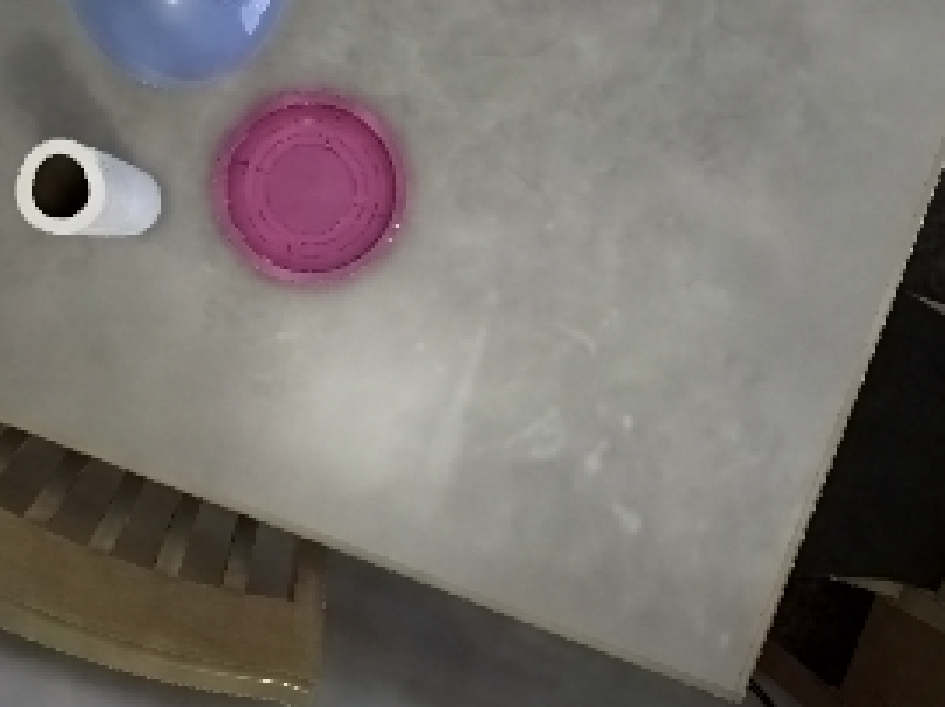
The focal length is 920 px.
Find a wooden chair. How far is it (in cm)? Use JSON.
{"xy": [901, 414], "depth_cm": 123.4}
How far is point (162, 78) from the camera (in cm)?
60.2
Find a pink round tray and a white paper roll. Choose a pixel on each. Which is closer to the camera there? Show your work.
Pink round tray: at (295, 176), depth ≈ 86.8 cm
White paper roll: at (61, 194), depth ≈ 66.1 cm
Comparison: 66.1 < 86.8
Closer to the camera: white paper roll
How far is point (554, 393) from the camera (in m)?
0.892
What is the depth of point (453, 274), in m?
0.883
